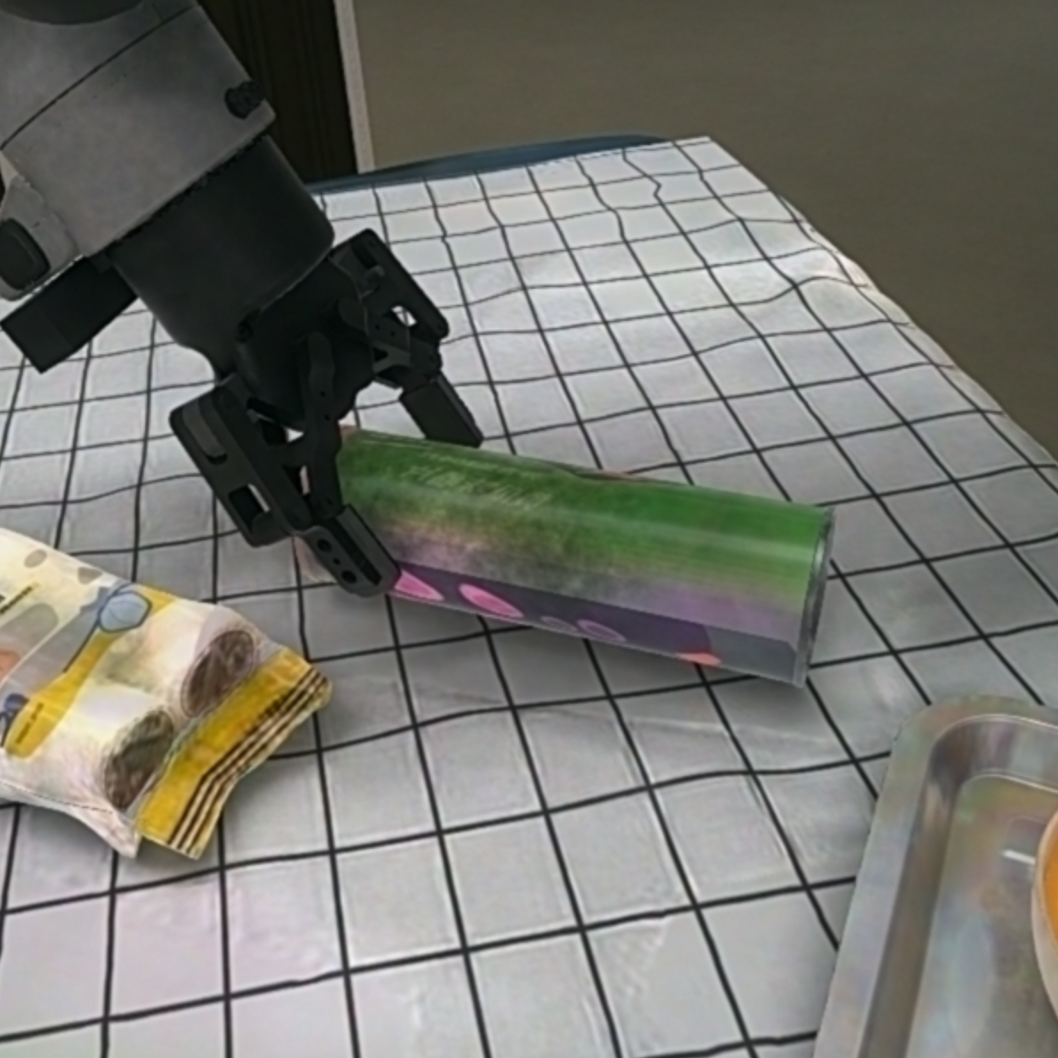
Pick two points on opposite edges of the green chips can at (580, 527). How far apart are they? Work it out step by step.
True size ≈ 6.4 cm
Endpoints: (563, 632), (590, 468)
Size in pixels = sqrt((590 - 563)^2 + (632 - 468)^2) = 166 px
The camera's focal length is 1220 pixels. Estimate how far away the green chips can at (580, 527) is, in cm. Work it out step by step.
Distance = focal length * true size / size in pixels = 1220 * 6.4 / 166 = 47.0 cm
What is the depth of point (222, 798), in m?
0.421
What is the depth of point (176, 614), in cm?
45.5
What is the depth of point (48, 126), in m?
0.403
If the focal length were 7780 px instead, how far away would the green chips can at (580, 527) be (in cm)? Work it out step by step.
Distance = focal length * true size / size in pixels = 7780 * 6.4 / 166 = 300.0 cm
